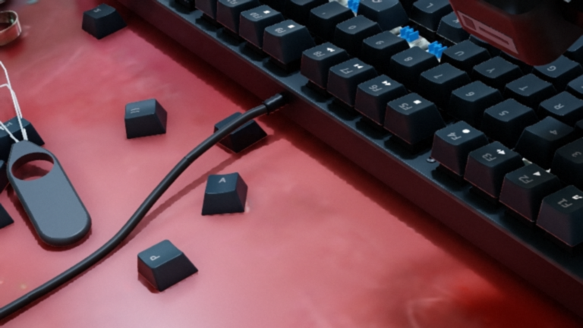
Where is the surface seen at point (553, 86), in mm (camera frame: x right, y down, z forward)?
(103, -30, 536)

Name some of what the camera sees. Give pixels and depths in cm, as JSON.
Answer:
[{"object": "loose black keycap", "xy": [220, 199], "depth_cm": 55.9}, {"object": "curved metallic band", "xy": [10, 33], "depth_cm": 70.7}, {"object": "dark grey keycap puller", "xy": [56, 193], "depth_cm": 57.7}, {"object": "black keyboard cable", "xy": [76, 269], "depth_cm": 54.0}]

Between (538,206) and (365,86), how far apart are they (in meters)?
0.10

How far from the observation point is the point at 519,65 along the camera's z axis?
55.8cm

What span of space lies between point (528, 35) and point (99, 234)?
231mm

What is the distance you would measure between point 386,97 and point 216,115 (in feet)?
0.36

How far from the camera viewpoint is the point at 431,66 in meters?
0.56

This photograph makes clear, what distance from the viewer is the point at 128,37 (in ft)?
2.28

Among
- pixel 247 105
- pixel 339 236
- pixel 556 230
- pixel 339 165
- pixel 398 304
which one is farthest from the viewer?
pixel 247 105

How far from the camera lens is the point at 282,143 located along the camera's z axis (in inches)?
23.53

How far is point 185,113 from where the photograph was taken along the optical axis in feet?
2.06

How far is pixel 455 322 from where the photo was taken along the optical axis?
19.26 inches

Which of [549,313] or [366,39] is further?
[366,39]

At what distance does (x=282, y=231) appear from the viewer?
54.7 cm

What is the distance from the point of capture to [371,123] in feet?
1.81

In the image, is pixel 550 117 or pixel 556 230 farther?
pixel 550 117

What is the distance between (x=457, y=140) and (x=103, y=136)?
0.19 m

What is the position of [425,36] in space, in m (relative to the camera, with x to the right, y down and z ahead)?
(0.060, -0.057, 0.610)
